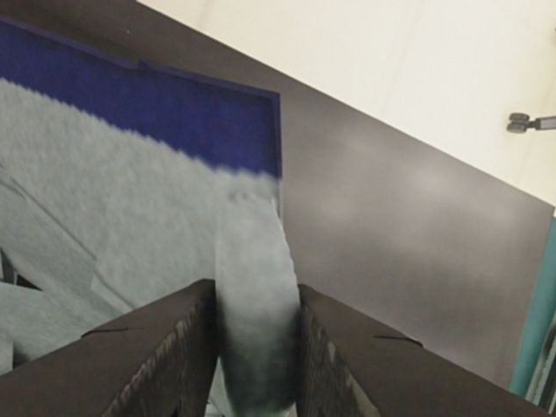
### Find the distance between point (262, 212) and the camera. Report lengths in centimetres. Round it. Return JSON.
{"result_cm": 8}

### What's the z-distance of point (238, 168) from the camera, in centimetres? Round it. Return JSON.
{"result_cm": 9}

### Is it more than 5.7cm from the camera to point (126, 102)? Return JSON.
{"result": true}

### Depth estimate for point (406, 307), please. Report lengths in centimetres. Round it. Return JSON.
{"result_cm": 39}

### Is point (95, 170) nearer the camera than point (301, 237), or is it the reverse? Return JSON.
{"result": "point (95, 170)"}

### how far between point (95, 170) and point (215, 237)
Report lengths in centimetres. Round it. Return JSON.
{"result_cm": 5}

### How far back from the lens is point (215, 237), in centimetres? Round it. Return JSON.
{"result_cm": 9}

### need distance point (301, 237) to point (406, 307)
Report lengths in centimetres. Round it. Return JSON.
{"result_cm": 11}

